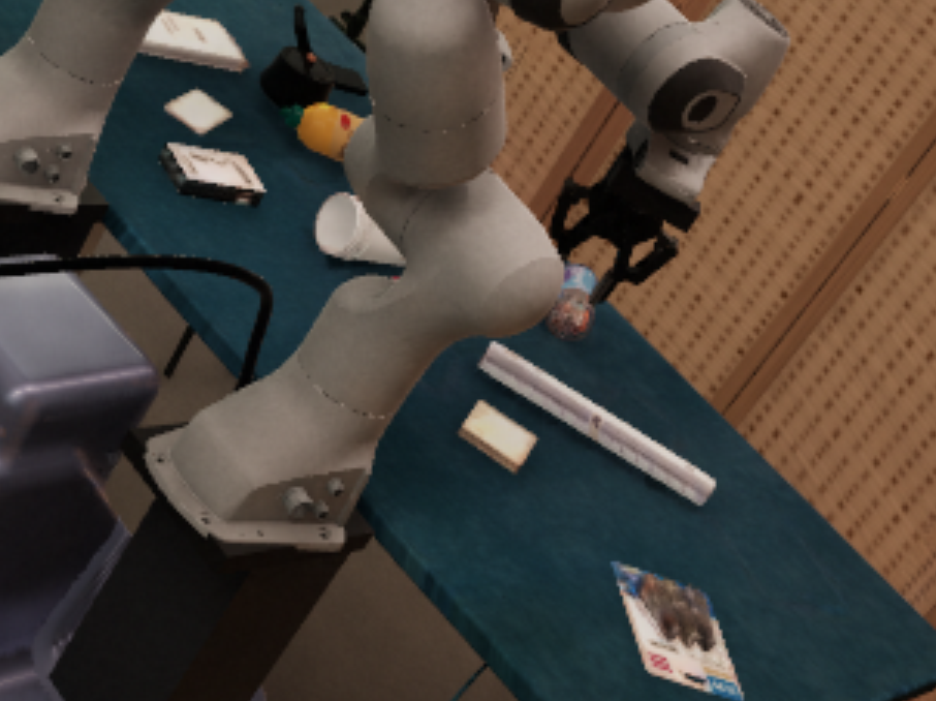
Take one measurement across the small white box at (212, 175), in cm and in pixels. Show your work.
Physical size: about 12.0 cm
Edge pixels: (161, 166), (260, 184)
Size in the image = sqrt((260 - 161)^2 + (184 - 166)^2) = 101 px
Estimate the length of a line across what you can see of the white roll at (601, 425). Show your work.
Physical size: about 30.6 cm
Edge pixels: (485, 353), (709, 493)
Size in the image = sqrt((709 - 485)^2 + (493 - 353)^2) = 264 px
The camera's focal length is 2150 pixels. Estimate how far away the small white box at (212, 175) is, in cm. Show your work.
Depth = focal length * physical size / size in the image = 2150 * 12.0 / 101 = 255.4 cm
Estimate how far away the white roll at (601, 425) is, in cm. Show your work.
Depth = focal length * physical size / size in the image = 2150 * 30.6 / 264 = 249.2 cm
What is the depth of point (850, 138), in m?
3.21
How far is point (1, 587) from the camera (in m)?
2.17
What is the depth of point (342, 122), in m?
2.69
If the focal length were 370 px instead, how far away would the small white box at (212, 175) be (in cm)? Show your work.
Depth = focal length * physical size / size in the image = 370 * 12.0 / 101 = 44.0 cm
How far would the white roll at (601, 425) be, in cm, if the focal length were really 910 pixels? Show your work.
Depth = focal length * physical size / size in the image = 910 * 30.6 / 264 = 105.5 cm
